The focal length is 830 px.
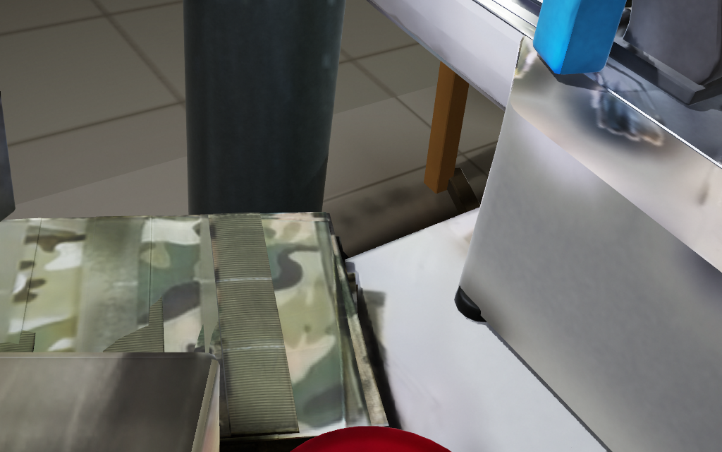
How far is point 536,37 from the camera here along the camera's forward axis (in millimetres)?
364

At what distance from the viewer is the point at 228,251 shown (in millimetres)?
378

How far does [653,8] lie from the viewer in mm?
355

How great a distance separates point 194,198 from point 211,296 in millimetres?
690

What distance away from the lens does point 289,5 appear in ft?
2.697

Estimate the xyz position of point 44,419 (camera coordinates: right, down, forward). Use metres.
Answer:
(-0.067, 0.041, 0.175)

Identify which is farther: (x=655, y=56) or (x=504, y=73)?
(x=504, y=73)

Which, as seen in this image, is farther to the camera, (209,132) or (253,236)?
(209,132)

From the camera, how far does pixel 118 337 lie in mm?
335

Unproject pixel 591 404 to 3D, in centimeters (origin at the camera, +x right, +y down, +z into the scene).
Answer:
(9.9, 7.6, 35.4)

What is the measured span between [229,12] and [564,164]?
58.1cm

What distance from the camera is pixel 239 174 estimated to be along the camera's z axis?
37.69 inches

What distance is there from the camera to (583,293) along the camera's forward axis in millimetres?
335

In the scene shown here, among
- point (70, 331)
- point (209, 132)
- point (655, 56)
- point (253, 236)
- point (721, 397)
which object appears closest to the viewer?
point (721, 397)

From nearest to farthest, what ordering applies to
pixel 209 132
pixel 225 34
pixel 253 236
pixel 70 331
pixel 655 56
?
pixel 70 331 < pixel 655 56 < pixel 253 236 < pixel 225 34 < pixel 209 132

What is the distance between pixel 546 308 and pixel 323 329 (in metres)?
0.097

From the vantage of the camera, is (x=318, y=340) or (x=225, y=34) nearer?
(x=318, y=340)

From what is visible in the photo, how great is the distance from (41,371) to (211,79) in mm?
740

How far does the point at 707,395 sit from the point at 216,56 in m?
0.677

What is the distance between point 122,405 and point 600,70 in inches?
10.24

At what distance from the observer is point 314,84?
0.905 metres

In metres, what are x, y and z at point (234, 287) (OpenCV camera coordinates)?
(-0.055, 0.027, 0.362)

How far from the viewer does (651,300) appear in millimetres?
304
